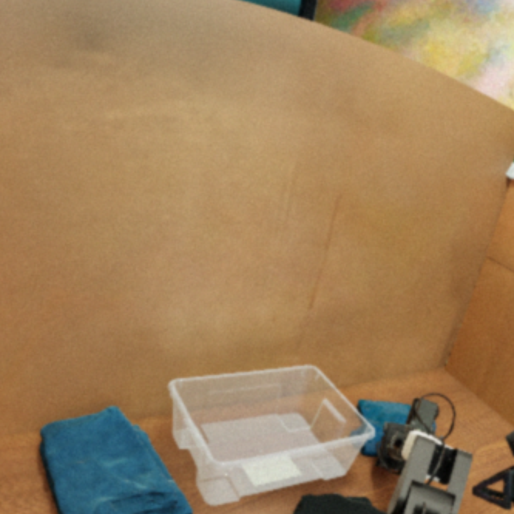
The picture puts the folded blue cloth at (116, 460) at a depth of 35.9 inches.
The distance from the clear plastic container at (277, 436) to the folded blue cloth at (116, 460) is 15.7 inches.
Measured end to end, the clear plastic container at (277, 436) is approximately 16.6 inches.
